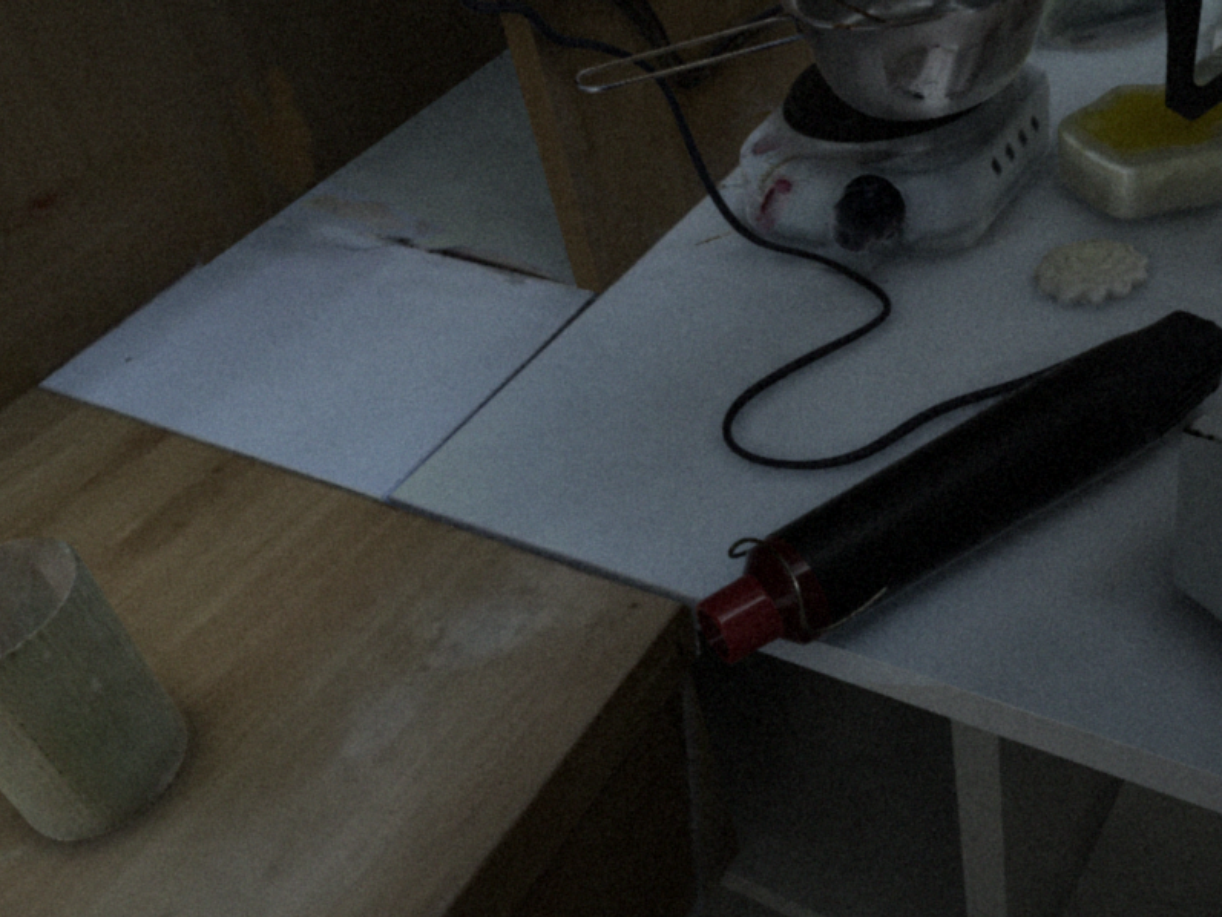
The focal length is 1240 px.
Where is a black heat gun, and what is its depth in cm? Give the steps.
Pixel: (1167, 358)
Edges: (939, 435), (995, 537)
Size in pixels = √((995 − 939)² + (537 − 435)²) = 116 px
Real size ≈ 4.2 cm
Depth = focal length × real size ÷ size in pixels = 1240 × 4.2 ÷ 116 = 44.9 cm
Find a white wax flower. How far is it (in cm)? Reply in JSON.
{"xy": [1084, 273], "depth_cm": 56.2}
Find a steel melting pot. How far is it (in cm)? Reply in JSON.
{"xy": [886, 68], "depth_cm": 56.4}
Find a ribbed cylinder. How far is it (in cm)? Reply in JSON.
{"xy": [46, 643], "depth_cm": 41.5}
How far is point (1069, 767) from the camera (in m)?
0.53
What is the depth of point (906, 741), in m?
0.67
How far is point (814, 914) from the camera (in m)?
0.61
